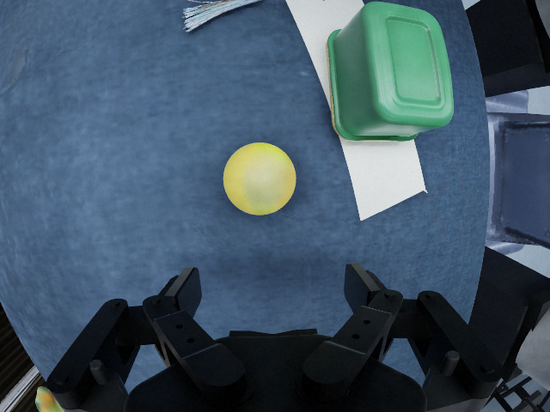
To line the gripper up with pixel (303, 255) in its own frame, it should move 27 mm to the right and 10 mm down.
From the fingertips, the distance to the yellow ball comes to 54 mm.
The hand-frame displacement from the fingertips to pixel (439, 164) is 153 mm to the right, 70 mm up and 63 mm forward.
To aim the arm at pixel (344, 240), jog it 62 mm to the right and 2 mm up.
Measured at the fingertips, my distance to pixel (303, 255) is 70 mm.
